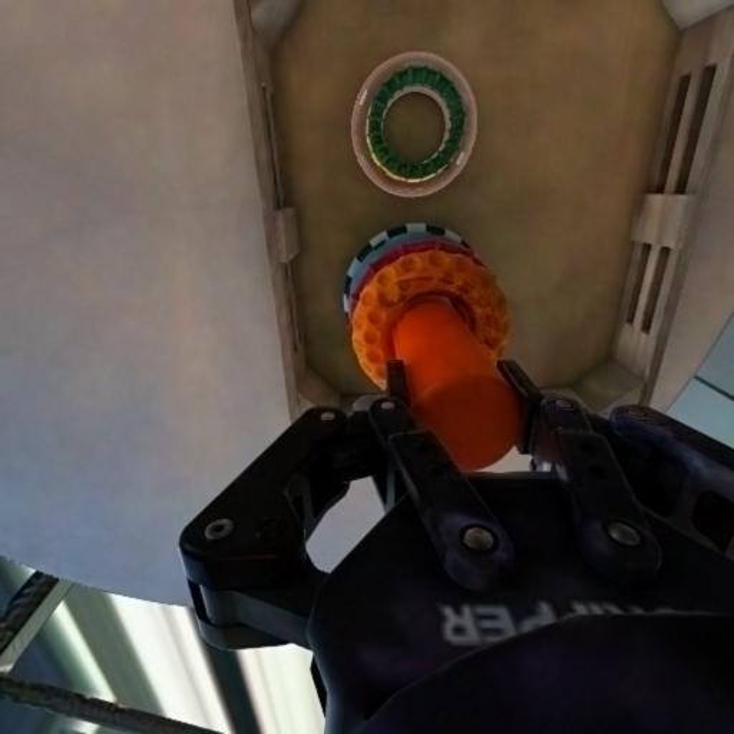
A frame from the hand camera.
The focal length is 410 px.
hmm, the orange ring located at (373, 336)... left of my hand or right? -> Left.
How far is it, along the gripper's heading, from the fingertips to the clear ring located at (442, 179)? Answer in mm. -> Approx. 150 millimetres.
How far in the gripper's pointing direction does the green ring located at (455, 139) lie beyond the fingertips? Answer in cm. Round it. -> Approx. 14 centimetres.
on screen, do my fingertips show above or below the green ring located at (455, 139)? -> Below.
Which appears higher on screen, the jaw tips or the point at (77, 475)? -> The jaw tips.
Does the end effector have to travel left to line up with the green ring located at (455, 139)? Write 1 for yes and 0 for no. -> 0
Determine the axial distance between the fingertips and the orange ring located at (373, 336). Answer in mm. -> Approx. 55 millimetres.
